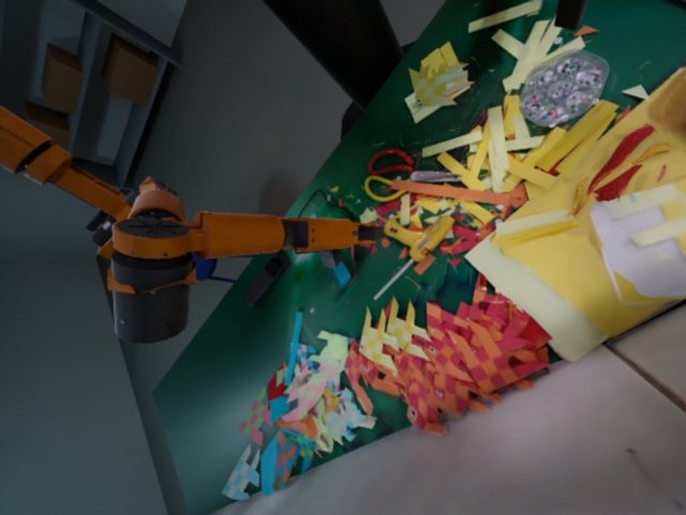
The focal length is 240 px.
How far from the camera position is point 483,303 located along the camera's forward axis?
0.428 meters

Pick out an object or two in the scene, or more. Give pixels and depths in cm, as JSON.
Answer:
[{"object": "yellow paper sheet", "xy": [620, 303], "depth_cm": 34.3}, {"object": "long orange paper strip", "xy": [475, 194], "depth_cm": 43.7}, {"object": "pale strip", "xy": [436, 149], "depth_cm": 47.3}, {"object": "pastel checkered fish", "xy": [237, 487], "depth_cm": 80.9}]

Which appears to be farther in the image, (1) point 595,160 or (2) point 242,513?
(2) point 242,513

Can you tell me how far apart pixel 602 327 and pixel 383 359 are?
350 millimetres

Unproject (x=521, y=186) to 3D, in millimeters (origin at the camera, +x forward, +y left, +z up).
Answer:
(405, -298, 119)

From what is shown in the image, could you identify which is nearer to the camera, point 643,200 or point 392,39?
point 643,200

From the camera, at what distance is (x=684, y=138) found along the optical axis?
1.027 feet

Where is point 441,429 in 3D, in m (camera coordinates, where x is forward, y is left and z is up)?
(0.408, -0.165, -0.289)

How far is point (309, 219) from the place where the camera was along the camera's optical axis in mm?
277

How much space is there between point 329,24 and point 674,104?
0.504 meters

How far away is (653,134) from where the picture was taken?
1.072 feet

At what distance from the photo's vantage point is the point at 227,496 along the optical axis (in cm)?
84.2

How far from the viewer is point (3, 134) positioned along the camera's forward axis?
0.996 feet

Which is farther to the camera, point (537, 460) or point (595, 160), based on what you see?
point (595, 160)

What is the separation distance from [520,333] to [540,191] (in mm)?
230

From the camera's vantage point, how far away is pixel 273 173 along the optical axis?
1.773 metres

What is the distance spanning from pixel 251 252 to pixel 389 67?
54.3cm

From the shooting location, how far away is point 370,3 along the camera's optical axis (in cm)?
42.7
